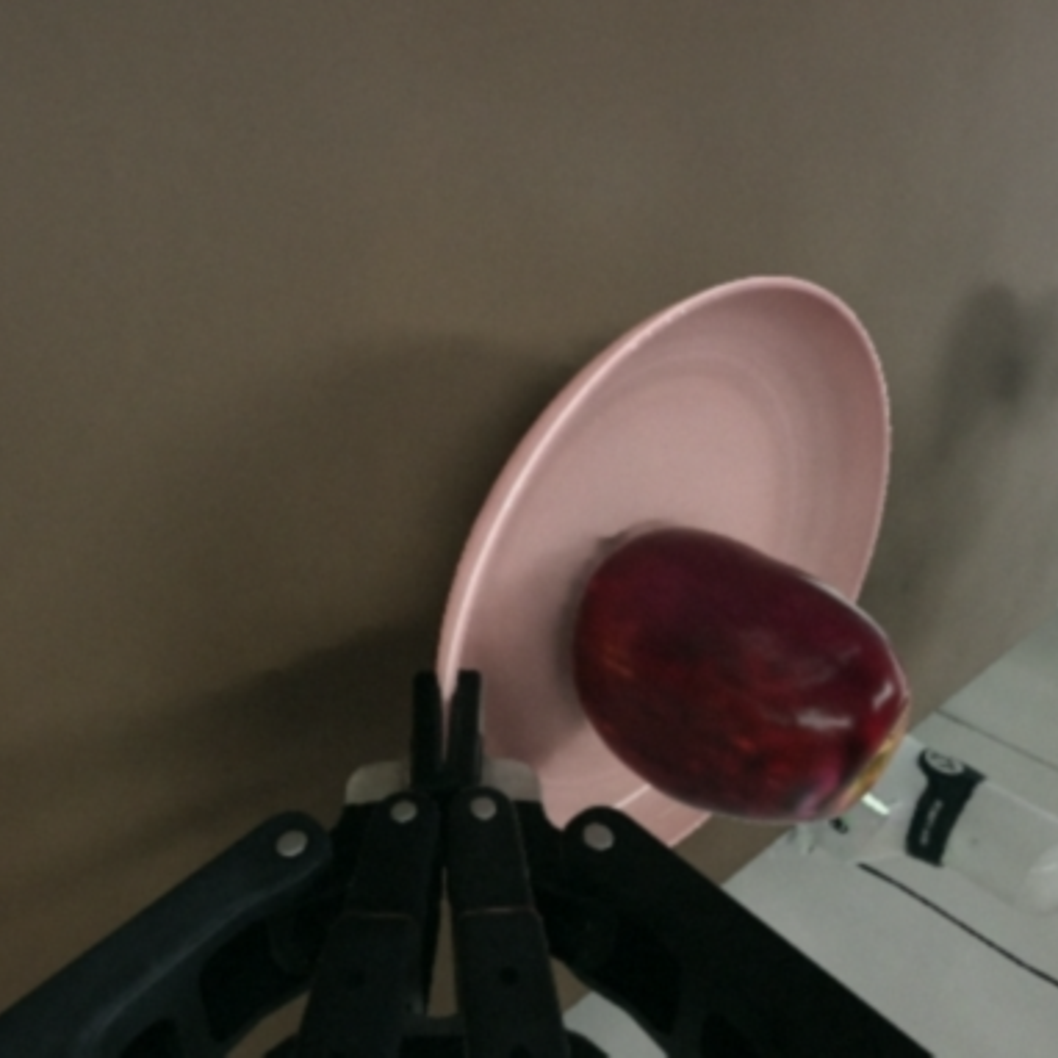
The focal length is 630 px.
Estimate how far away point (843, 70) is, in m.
0.270
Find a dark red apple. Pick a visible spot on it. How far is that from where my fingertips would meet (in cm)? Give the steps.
Where the fingertips would meet: at (451, 703), depth ≈ 15.4 cm
Dark red apple: at (693, 646), depth ≈ 14.6 cm
Forward = object depth - fingertip depth = 14.6 - 15.4 = -0.8 cm
Right of the fingertips ≈ 5.7 cm
Down from the fingertips ≈ -1.6 cm
Total distance = sqrt(forward^2 + right^2 + down^2) = sqrt((-0.8)^2 + 5.7^2 + (-1.6)^2) = 6.0 cm
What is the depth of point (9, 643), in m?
0.152
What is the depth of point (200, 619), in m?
0.177
